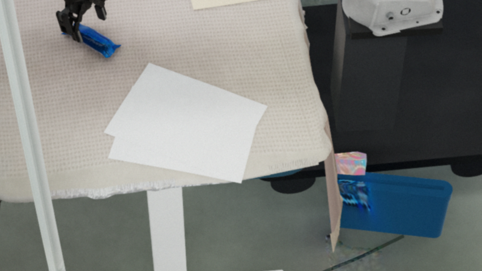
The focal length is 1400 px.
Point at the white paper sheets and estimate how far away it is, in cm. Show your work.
Pixel: (146, 120)
Edge pixels: (119, 107), (249, 151)
Size in the image = √((249 - 119)² + (151 - 107)²) = 137 px
True size ≈ 30.4 cm
Depth = focal length · true size / size in the image = 1400 · 30.4 / 137 = 310.7 cm
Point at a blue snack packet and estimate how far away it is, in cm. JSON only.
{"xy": [103, 42], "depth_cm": 315.4}
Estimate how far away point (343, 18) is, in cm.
318.3
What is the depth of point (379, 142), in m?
3.67
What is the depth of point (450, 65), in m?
3.81
